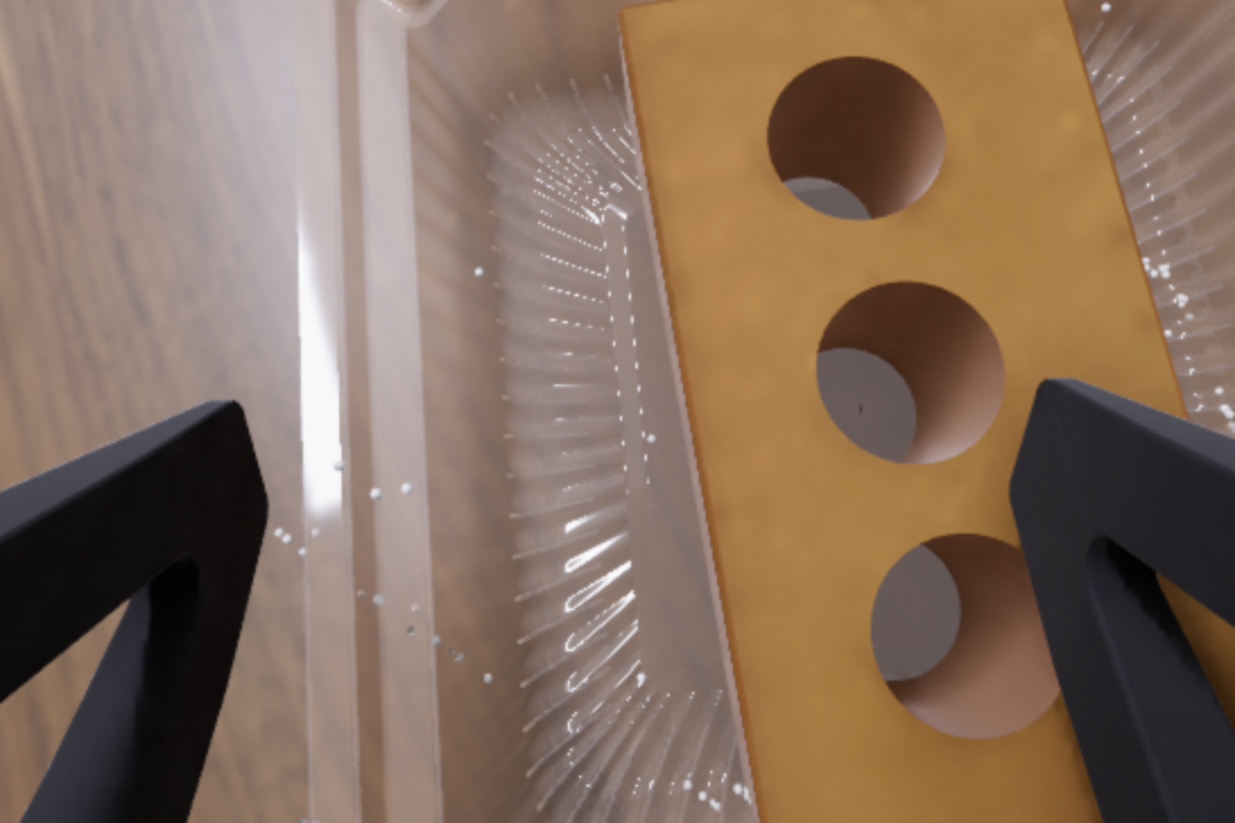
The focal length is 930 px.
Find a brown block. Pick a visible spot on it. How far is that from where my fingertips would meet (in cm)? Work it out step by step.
Where the fingertips would meet: pixel (633, 447), depth ≈ 8.9 cm
Brown block: pixel (754, 286), depth ≈ 10.6 cm
Ahead = object depth - fingertip depth = 10.6 - 8.9 = 1.7 cm
Right of the fingertips ≈ 1.4 cm
Down from the fingertips ≈ -1.6 cm
Total distance = sqrt(ahead^2 + right^2 + down^2) = sqrt(1.7^2 + 1.4^2 + (-1.6)^2) = 2.7 cm
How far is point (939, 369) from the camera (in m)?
0.12
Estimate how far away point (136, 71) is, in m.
0.16
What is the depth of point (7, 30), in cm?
16.4
